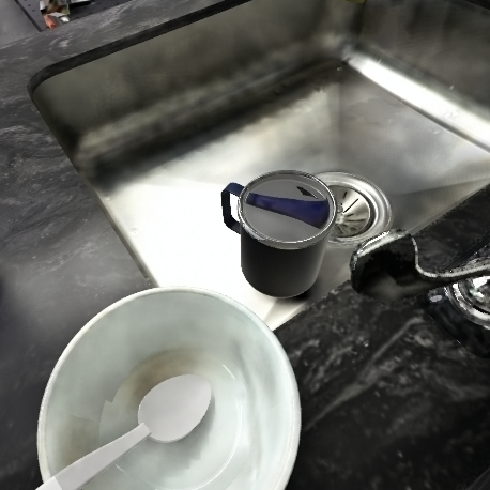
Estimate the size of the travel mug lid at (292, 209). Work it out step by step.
Actual size ≈ 9.1 cm
Opposite edges: (236, 209), (337, 209)
Apparent size = 337 - 236 = 101 px
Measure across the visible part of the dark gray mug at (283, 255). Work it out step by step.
Actual size ≈ 11.4 cm
Opposite edges: (226, 226), (318, 273)
Apparent size = √((318 - 226)² + (273 - 226)²) = 103 px
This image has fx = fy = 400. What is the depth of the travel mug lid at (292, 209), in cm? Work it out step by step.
Distance from the camera = focal length × actual size / apparent size = 400 × 9.1 / 101 = 36.0 cm
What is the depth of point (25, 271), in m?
0.289
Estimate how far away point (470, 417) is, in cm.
21.3
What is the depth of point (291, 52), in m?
0.679
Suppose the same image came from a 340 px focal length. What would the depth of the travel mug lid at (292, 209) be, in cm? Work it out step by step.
Distance from the camera = focal length × actual size / apparent size = 340 × 9.1 / 101 = 30.6 cm
